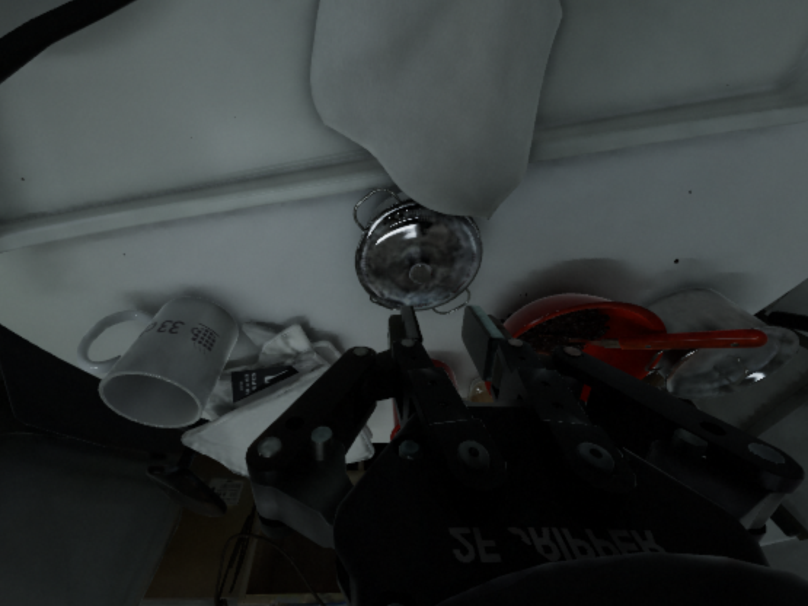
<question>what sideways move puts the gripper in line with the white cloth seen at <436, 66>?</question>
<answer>0.2cm left</answer>
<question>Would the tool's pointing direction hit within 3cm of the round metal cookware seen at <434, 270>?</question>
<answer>Yep</answer>
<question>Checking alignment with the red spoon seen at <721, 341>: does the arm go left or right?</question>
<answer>Right</answer>
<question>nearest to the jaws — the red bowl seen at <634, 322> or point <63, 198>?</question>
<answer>The red bowl seen at <634, 322></answer>
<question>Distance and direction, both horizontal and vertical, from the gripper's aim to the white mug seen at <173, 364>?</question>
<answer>19.8cm left, 7.3cm down</answer>
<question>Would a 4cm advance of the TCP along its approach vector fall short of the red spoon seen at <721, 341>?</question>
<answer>Yep</answer>
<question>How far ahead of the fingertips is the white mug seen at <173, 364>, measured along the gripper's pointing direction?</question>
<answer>Approximately 6.2cm</answer>
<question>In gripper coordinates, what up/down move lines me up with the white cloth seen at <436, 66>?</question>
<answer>12.7cm up</answer>
